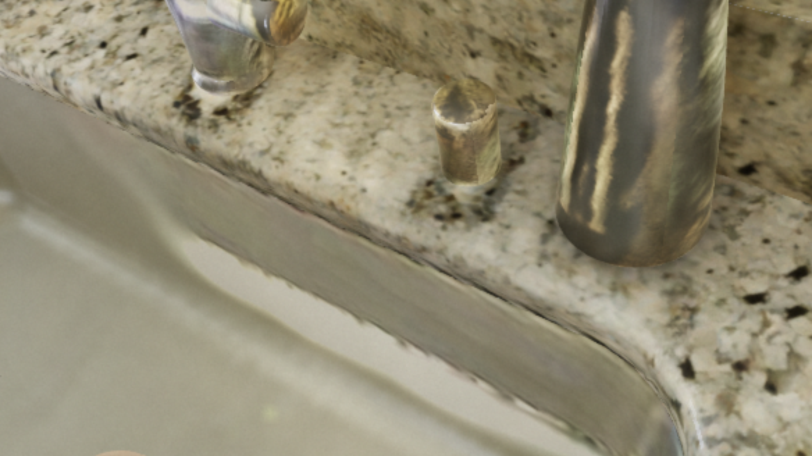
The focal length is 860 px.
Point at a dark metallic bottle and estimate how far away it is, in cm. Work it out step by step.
Position in the image: (618, 149)
Endpoints: (574, 61), (724, 80)
Size in the image = sqrt((724 - 574)**2 + (80 - 61)**2) = 151 px
Real size ~ 6.1 cm
Depth = focal length * real size / size in the image = 860 * 6.1 / 151 = 34.7 cm
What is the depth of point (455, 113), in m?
0.444
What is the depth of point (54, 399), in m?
0.753
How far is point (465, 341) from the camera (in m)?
0.526
